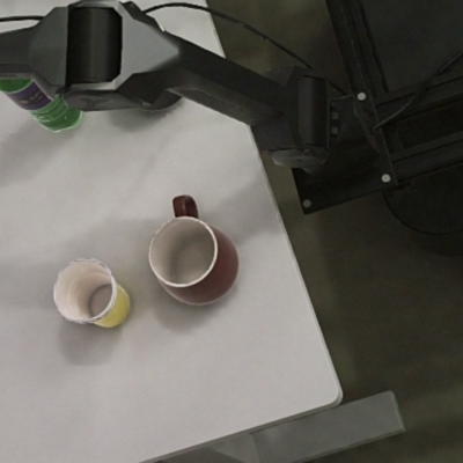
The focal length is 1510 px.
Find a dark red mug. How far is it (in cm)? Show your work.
Location: (201, 270)
Edges: (162, 225), (225, 293)
Apparent size = sqrt((225 - 162)^2 + (293 - 225)^2) = 93 px
Physical size ≈ 10.6 cm
Depth = focal length * physical size / apparent size = 1510 * 10.6 / 93 = 172.1 cm
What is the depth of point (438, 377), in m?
2.40
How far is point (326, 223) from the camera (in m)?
2.53
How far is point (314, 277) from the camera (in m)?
2.51
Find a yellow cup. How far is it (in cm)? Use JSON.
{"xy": [123, 305], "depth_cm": 172.7}
